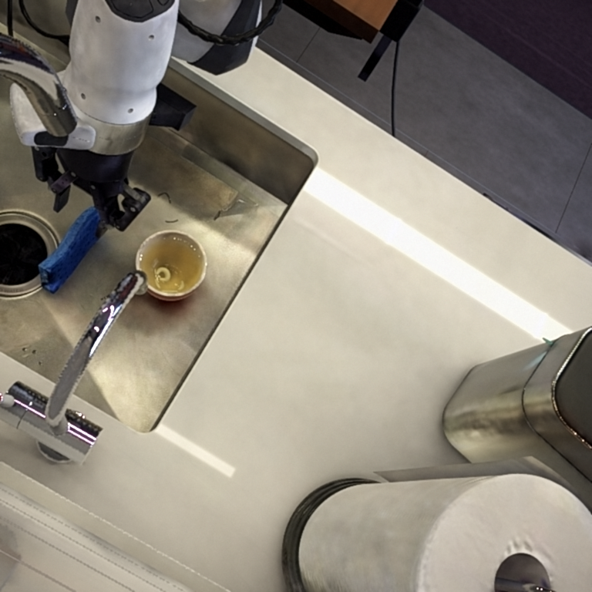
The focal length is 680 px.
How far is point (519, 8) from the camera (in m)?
2.261
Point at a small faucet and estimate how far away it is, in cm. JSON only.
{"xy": [62, 439], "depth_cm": 61.8}
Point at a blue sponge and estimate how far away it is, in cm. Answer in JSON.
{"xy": [55, 262], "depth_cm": 84.9}
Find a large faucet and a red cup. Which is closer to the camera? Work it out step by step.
Large faucet: at (60, 116), depth ≈ 52.2 cm
Red cup: at (167, 280), depth ≈ 89.4 cm
Compare the depths: 52.2 < 89.4
Answer: large faucet
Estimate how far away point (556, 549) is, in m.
0.464
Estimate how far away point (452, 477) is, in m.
0.611
